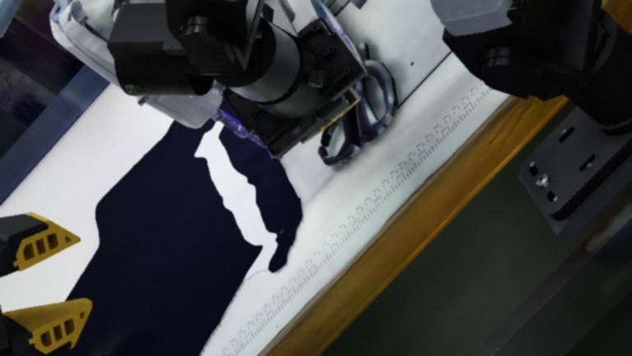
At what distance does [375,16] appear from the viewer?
5.383 ft

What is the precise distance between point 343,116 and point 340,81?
6.52 inches

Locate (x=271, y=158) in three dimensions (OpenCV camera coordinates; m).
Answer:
(-0.039, -0.017, 1.636)

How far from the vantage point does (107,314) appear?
1.717 m

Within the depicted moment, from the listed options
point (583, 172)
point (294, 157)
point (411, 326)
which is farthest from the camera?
point (411, 326)

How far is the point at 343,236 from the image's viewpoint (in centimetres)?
150.3

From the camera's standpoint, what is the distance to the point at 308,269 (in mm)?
1516

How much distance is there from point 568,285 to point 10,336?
1000 mm

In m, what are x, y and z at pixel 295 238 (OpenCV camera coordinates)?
(-0.018, 0.051, 1.551)

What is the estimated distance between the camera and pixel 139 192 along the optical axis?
179.3 centimetres

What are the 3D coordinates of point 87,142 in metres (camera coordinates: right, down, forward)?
(-0.241, -0.038, 1.936)

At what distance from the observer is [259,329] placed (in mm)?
1524

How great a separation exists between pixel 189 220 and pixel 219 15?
0.470 metres

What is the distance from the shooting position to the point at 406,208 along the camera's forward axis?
1462 mm

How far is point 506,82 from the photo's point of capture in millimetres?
1224

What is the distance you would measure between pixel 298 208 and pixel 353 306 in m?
0.118

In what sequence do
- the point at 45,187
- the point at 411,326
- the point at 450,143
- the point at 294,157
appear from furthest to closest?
the point at 411,326
the point at 45,187
the point at 294,157
the point at 450,143

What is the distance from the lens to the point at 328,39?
141.7 cm

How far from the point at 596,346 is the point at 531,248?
0.236m

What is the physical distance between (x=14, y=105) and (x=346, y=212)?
148.7cm

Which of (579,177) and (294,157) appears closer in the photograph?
(579,177)

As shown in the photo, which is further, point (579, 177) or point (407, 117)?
point (407, 117)
